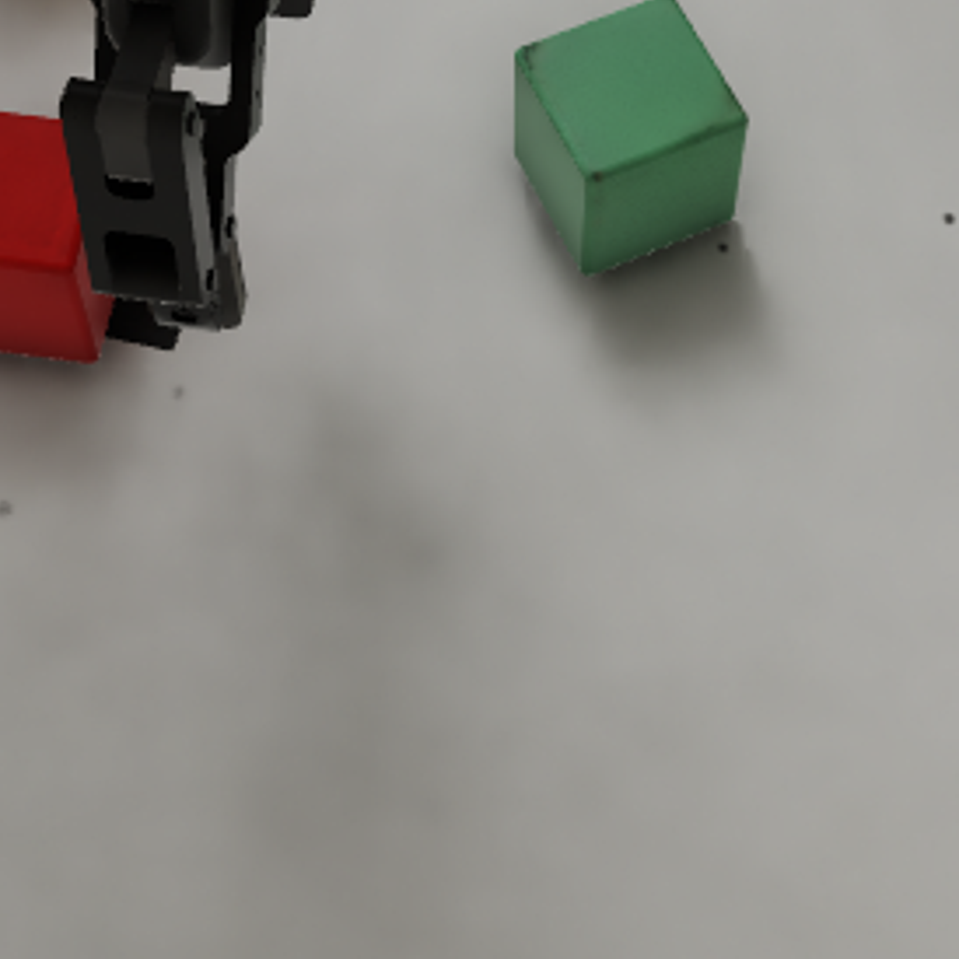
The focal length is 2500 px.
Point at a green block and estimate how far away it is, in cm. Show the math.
Pixel: (670, 138)
Opposite edges: (586, 21), (672, 241)
Apparent size = sqrt((672 - 586)**2 + (241 - 21)**2) = 236 px
Actual size ~ 6.4 cm
Distance = focal length * actual size / apparent size = 2500 * 6.4 / 236 = 67.8 cm
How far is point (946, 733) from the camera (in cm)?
63.1
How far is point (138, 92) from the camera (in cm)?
48.9
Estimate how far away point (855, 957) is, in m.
0.605
